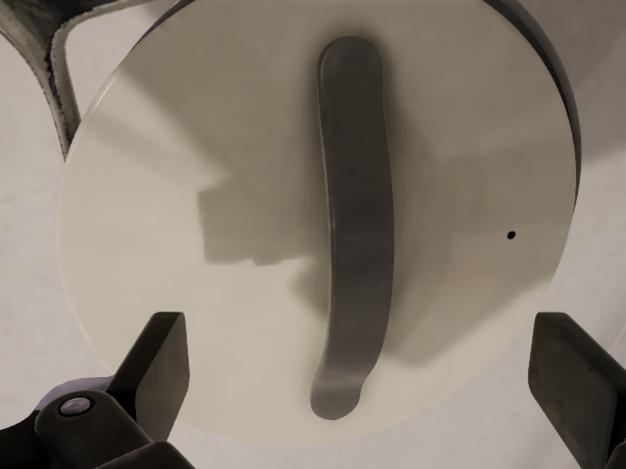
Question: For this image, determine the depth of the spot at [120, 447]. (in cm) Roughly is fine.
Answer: 8 cm

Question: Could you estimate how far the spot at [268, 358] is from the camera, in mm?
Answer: 222 mm

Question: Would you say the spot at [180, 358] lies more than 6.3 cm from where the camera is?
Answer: Yep

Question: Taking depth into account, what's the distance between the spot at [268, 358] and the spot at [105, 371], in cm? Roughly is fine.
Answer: 17 cm

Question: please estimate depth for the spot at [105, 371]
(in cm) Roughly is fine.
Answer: 35 cm

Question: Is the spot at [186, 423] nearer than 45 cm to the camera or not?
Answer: Yep

